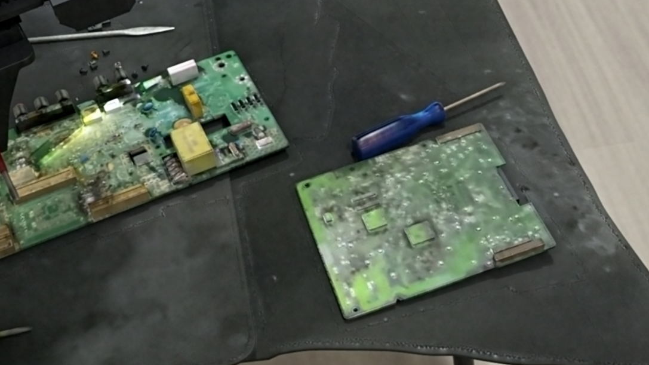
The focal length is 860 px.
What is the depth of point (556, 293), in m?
0.453
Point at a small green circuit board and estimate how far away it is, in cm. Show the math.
Location: (397, 226)
Edges: (319, 252), (511, 185)
Apparent size = sqrt((511 - 319)**2 + (252 - 185)**2) = 203 px
Real size ~ 11.6 cm
Distance from the camera = focal length * real size / apparent size = 860 * 11.6 / 203 = 49.1 cm
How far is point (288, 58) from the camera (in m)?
0.590
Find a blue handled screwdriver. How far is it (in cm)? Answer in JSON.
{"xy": [380, 140], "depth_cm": 51.4}
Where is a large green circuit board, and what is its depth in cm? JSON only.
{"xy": [62, 139], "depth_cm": 54.4}
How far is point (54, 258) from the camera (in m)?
0.487
